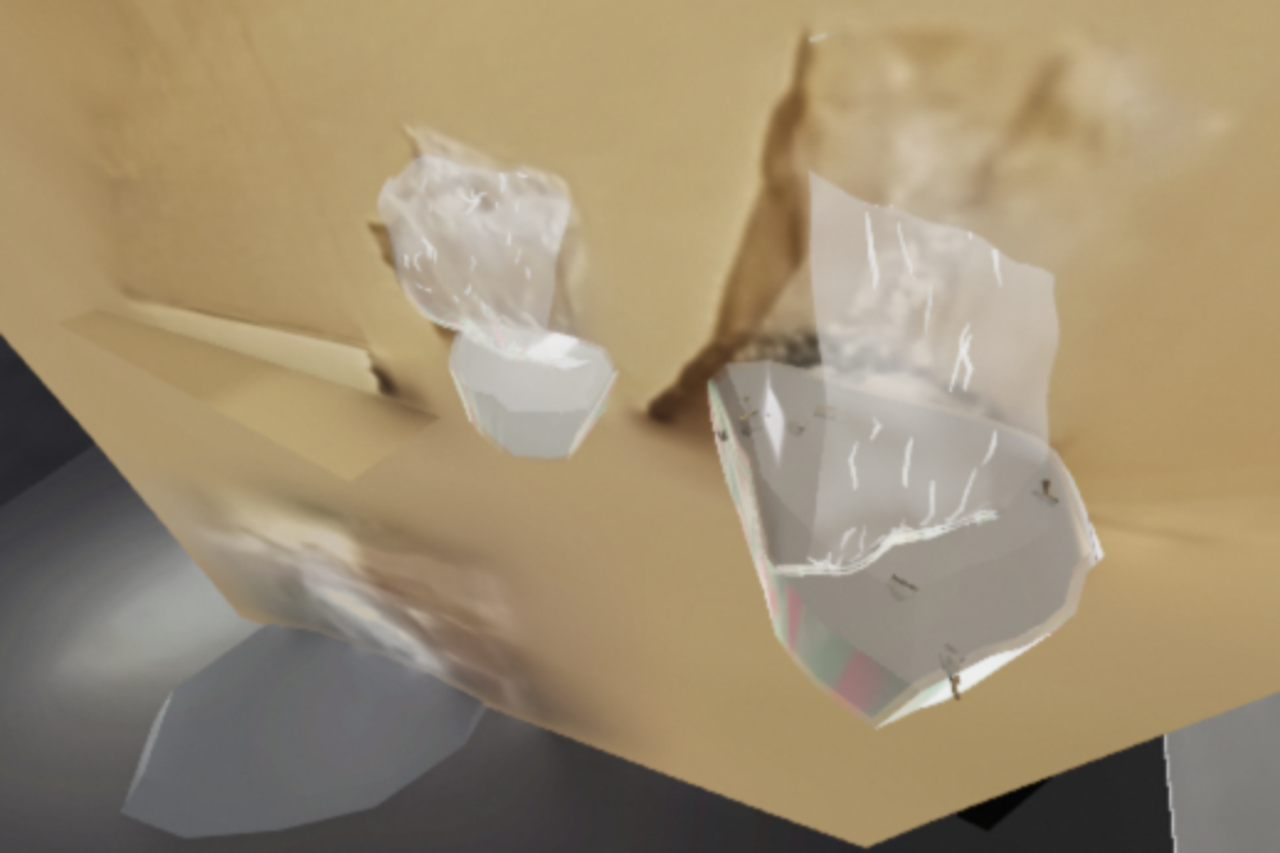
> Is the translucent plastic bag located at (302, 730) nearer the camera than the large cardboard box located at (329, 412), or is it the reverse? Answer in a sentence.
In this photo, of the translucent plastic bag located at (302, 730) and the large cardboard box located at (329, 412), the one closer to the camera is the large cardboard box.
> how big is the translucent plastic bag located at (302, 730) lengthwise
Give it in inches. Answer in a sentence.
Taking its longest dimension, the translucent plastic bag located at (302, 730) measures about 11.6 inches.
